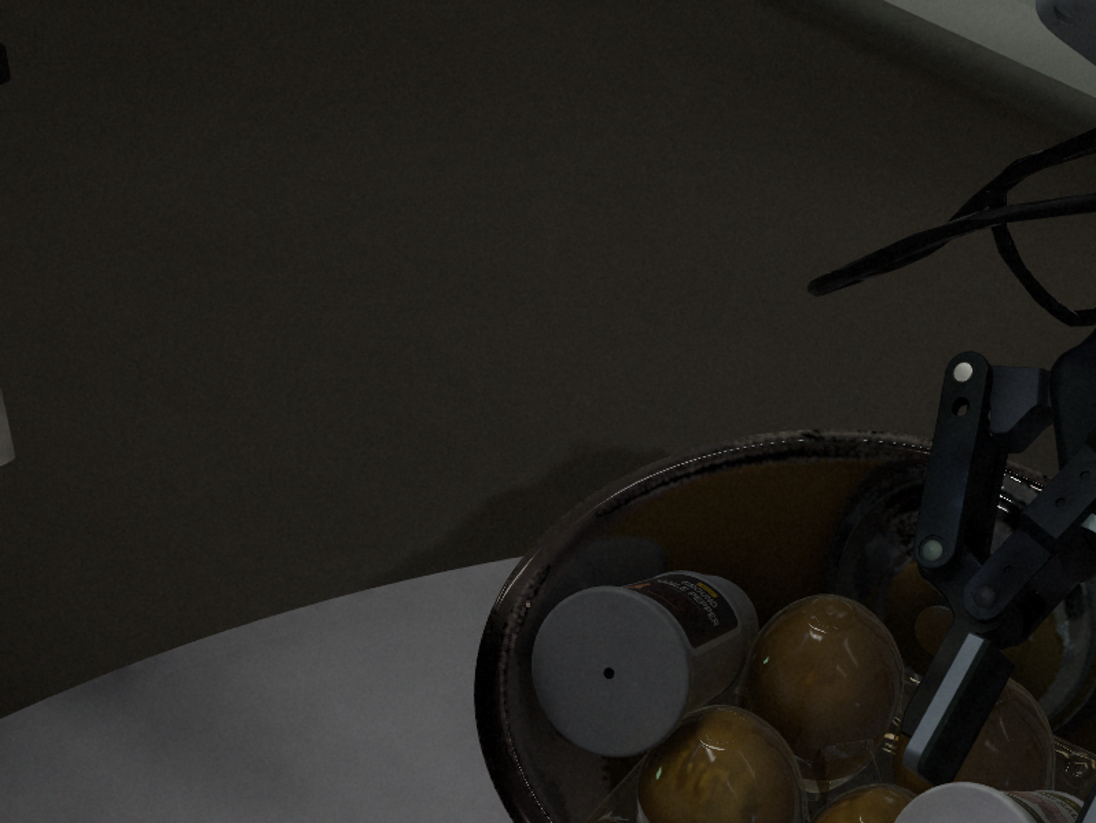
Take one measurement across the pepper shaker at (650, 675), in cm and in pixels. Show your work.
True size ≈ 4.2 cm
Edges: (632, 583), (663, 740)
Apparent size = √((663 − 632)² + (740 − 583)²) = 160 px
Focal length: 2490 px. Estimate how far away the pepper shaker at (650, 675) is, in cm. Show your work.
Distance from the camera = focal length × true size / apparent size = 2490 × 4.2 / 160 = 65.4 cm
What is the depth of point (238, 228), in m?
2.023
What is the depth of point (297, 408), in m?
1.885
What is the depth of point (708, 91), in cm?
222.0
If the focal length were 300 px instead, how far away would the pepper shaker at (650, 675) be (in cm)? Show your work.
Distance from the camera = focal length × true size / apparent size = 300 × 4.2 / 160 = 7.9 cm
